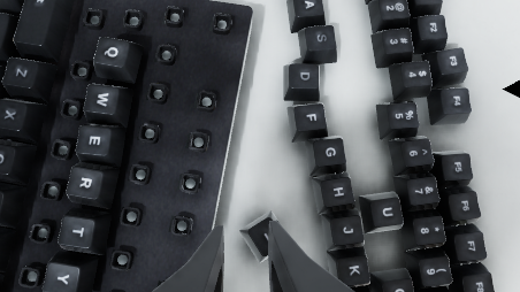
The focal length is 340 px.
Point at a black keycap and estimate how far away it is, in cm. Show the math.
Position in the image: (305, 6)
Opposite edges: (287, 14), (324, 9)
Span in pixels = √((324 − 287)² + (14 − 9)²) = 37 px
Actual span ≈ 1.8 cm
Distance = focal length × actual span / span in pixels = 340 × 1.8 / 37 = 16.5 cm
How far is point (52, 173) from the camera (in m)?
0.16
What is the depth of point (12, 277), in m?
0.15
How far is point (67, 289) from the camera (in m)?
0.14
